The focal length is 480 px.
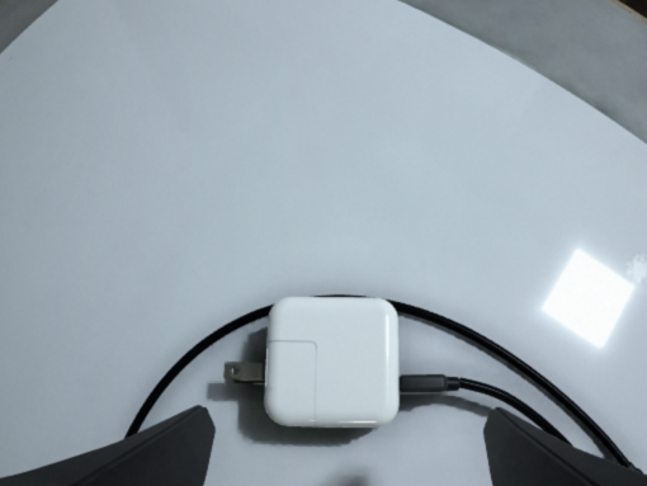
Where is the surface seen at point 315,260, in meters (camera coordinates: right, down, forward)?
(-0.003, 0.007, 0.200)

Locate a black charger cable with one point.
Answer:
(495, 349)

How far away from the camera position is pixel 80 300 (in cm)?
20.1

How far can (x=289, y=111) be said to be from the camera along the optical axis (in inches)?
9.08

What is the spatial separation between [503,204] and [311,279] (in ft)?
0.299

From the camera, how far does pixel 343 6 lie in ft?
0.849

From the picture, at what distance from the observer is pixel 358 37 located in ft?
0.813

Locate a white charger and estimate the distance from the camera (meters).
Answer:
(357, 358), 0.156 meters

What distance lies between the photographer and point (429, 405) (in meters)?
0.174

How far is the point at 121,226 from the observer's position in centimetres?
21.4

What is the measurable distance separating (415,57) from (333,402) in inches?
7.11

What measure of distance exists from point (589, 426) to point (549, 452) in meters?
0.113

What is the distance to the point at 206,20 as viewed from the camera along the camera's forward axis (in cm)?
26.2

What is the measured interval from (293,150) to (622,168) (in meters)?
0.164

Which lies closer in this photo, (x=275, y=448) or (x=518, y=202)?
(x=275, y=448)

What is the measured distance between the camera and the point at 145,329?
7.64 inches

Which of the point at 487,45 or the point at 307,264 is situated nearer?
the point at 307,264

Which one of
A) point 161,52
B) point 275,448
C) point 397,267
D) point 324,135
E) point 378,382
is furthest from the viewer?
point 161,52

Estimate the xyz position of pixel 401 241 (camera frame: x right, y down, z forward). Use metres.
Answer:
(0.033, -0.001, 0.201)
